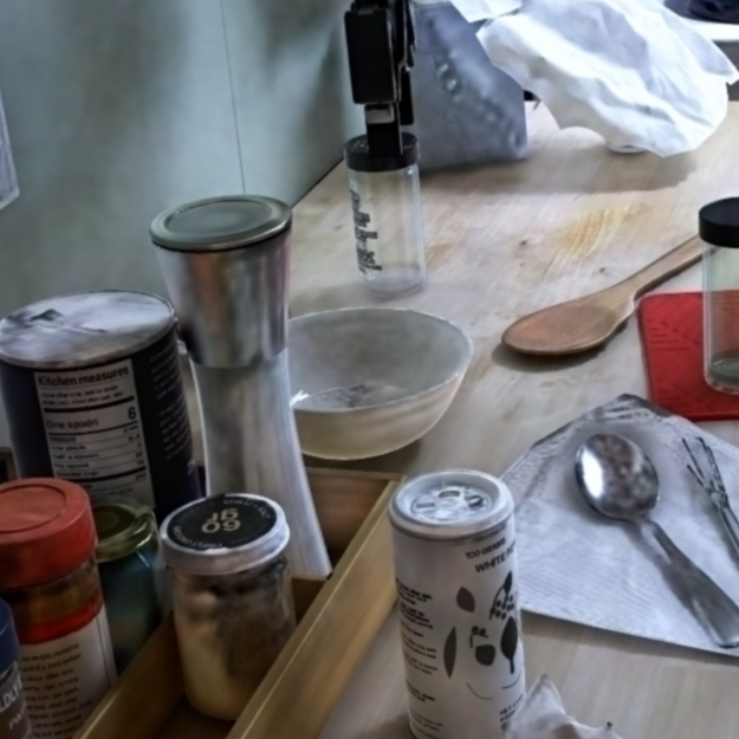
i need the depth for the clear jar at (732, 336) 98.6 centimetres
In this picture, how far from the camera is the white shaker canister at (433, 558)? 68.2 centimetres
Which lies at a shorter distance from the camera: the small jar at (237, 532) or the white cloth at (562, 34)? the small jar
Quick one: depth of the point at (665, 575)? 83.3 centimetres
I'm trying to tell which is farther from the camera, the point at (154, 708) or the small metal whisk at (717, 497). the small metal whisk at (717, 497)
